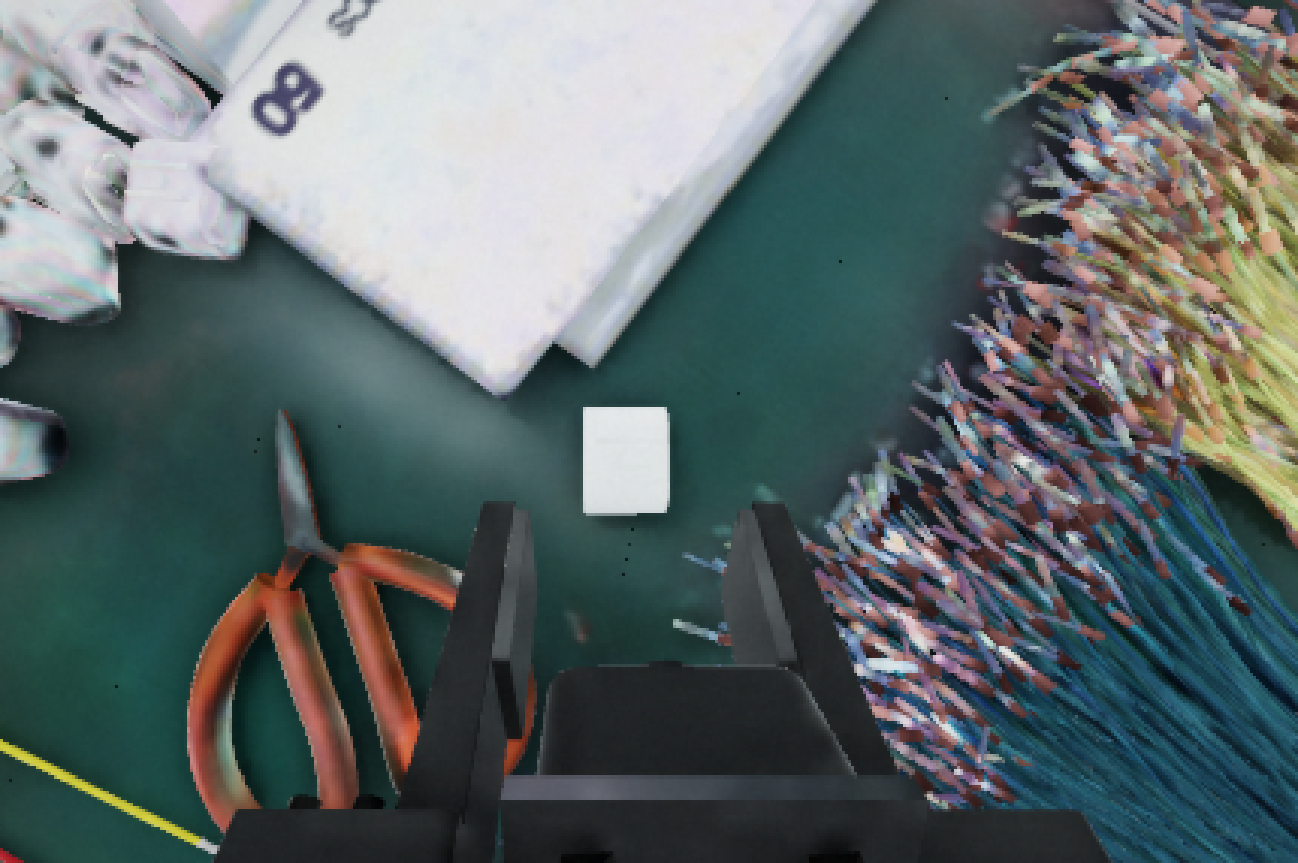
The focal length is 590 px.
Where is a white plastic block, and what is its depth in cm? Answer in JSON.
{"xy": [614, 448], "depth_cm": 15.8}
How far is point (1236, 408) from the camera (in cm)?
16.5
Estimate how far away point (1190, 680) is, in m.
0.150
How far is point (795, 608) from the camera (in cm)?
10.0
